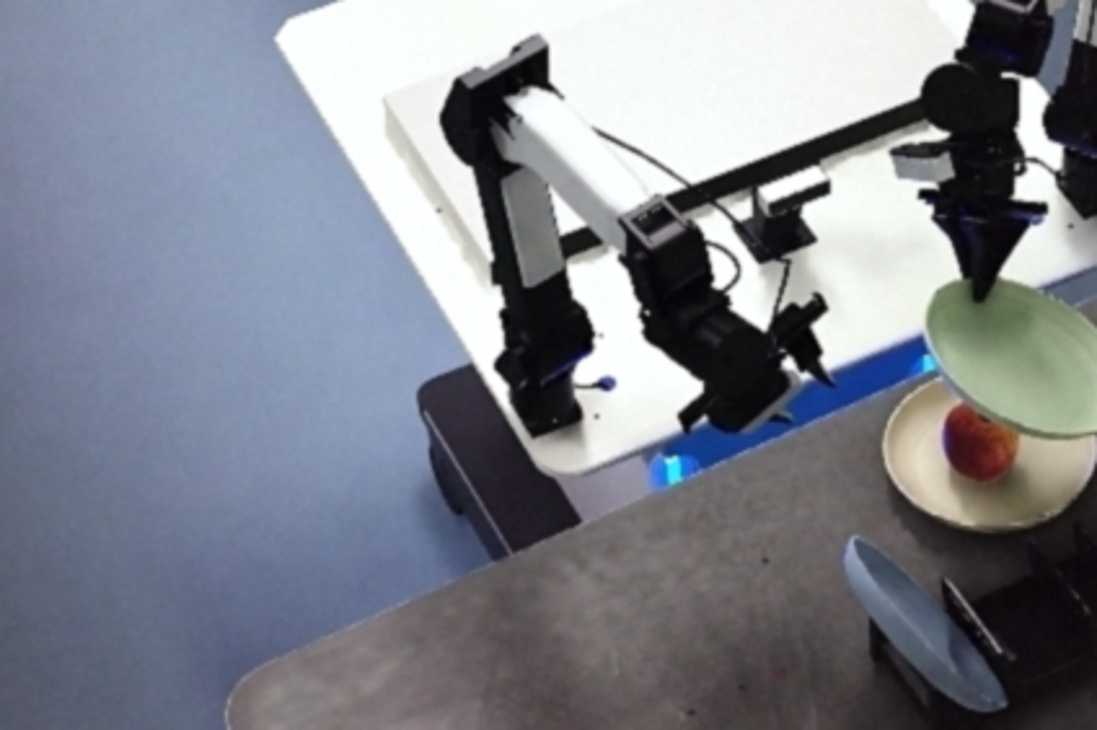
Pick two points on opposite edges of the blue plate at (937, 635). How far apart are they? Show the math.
Actual size ≈ 18.8 cm
Edges: (846, 546), (993, 711)
Size in the image = sqrt((993 - 846)^2 + (711 - 546)^2) = 221 px
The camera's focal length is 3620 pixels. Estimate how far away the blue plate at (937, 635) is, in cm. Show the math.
Depth = focal length * actual size / size in the image = 3620 * 18.8 / 221 = 307.9 cm
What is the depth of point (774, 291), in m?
3.551
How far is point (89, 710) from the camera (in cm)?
419.7
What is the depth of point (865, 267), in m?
3.566
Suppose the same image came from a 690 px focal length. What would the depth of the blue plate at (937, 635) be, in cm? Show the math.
Depth = focal length * actual size / size in the image = 690 * 18.8 / 221 = 58.7 cm
